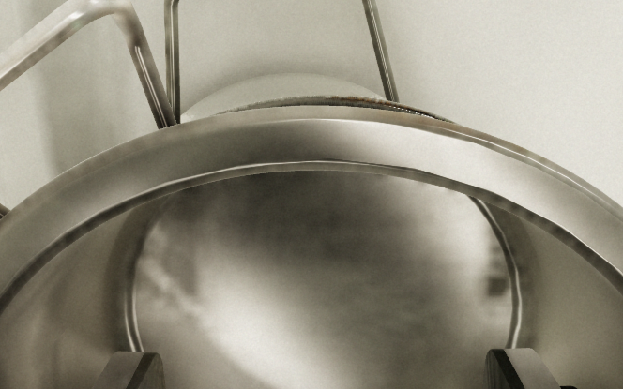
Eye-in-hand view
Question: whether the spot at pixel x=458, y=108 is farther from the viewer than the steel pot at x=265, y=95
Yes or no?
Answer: yes

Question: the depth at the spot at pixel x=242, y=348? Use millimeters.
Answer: 111mm

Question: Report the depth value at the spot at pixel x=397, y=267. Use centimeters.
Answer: 10.4cm

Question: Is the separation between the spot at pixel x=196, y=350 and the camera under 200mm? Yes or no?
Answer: yes

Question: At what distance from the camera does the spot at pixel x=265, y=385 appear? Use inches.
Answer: 4.5in

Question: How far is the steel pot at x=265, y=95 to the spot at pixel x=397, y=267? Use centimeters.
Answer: 4.1cm

